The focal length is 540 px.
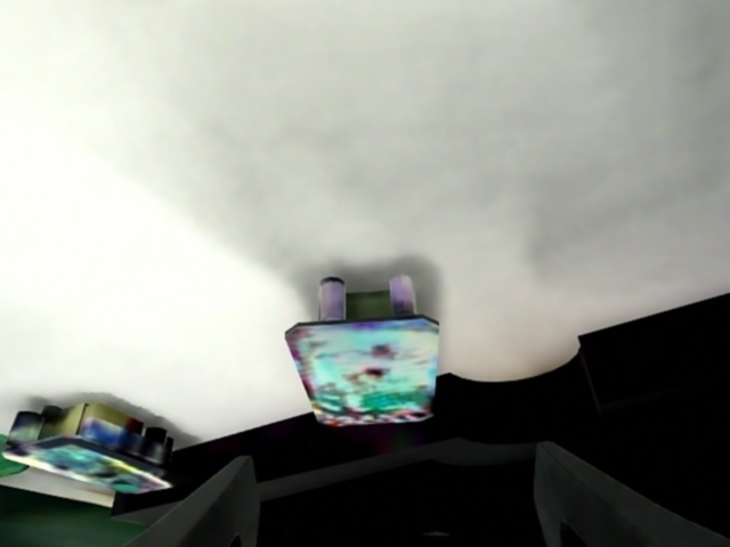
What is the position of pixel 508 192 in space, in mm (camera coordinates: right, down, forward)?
(32, -18, 120)

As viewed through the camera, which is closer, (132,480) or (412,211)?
(412,211)

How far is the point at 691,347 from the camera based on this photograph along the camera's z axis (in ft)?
0.505

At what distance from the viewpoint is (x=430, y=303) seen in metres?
0.156

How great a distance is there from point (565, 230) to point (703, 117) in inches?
1.47

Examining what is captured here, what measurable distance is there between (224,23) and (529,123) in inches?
2.32

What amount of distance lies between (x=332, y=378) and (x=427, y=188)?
0.208 feet

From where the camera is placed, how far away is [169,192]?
0.382 feet

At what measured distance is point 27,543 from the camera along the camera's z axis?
468 millimetres

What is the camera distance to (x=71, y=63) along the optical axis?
0.300 feet

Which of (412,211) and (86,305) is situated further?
(86,305)

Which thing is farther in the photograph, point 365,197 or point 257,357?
point 257,357

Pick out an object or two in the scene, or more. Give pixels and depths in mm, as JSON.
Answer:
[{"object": "circuit board", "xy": [103, 447], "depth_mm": 191}]

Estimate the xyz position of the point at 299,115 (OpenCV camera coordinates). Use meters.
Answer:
(-0.012, -0.030, 0.101)

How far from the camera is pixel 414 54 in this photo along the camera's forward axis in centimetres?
9.2

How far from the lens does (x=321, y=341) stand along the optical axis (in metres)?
0.134

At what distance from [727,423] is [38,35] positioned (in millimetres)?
180

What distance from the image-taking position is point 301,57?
0.301 ft
